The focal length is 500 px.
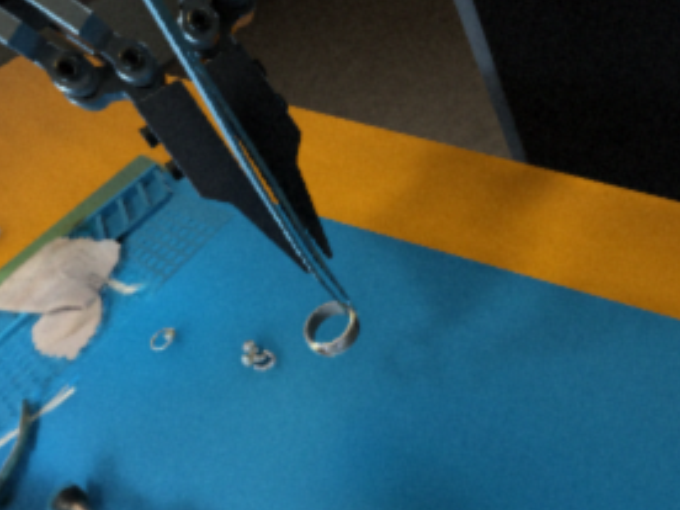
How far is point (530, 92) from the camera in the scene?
36.9cm

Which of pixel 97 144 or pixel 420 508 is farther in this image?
pixel 97 144

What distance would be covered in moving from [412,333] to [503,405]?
0.046 meters

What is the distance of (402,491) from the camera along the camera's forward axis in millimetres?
154

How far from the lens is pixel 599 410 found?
5.80 inches

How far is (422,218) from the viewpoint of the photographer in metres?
0.241

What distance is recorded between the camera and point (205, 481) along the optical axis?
0.602 feet

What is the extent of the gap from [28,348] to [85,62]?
0.731 feet

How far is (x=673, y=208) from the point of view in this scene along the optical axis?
0.624 ft

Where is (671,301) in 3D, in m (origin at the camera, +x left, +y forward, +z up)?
(-0.114, 0.164, -0.017)

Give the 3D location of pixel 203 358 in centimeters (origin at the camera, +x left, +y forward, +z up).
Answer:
(6.0, 22.8, -4.8)

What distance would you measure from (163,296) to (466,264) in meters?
0.160

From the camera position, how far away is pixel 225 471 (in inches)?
7.21

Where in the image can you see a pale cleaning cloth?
(67, 267)

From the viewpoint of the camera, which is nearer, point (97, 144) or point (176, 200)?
point (176, 200)

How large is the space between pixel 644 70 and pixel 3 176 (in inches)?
21.44

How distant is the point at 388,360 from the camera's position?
0.189m
